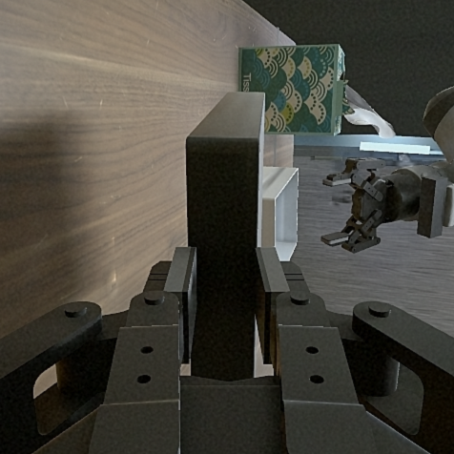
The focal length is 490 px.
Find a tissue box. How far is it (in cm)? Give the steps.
Position in the image: (285, 81)
Edge pixels: (294, 45), (297, 135)
Span in pixels = √((297 - 294)² + (135 - 45)²) = 90 px
Real span ≈ 11.2 cm
Distance = focal length × real span / span in pixels = 490 × 11.2 / 90 = 61.0 cm
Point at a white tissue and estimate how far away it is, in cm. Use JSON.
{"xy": [361, 106], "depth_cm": 68.2}
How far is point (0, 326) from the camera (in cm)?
25.3
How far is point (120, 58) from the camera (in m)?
0.352
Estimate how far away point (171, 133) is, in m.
0.447
